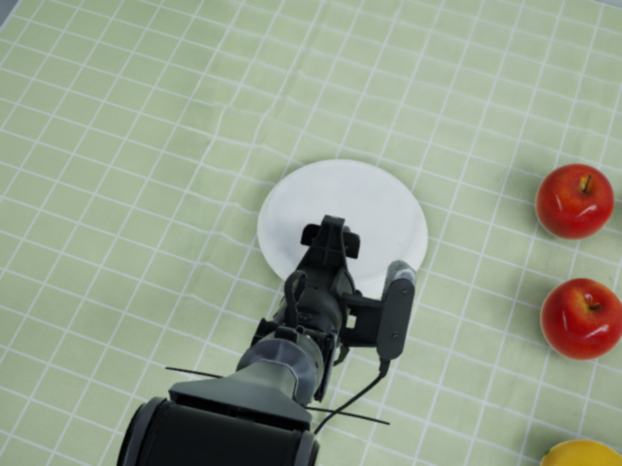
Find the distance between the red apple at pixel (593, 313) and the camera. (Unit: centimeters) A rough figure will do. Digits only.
88
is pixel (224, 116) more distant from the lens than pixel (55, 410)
yes
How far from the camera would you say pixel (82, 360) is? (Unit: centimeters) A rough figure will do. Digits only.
93
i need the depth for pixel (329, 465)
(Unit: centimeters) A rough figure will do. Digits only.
88
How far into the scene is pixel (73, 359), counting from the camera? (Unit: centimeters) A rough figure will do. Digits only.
94
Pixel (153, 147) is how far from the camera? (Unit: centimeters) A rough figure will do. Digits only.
105
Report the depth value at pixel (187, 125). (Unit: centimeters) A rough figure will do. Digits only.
107
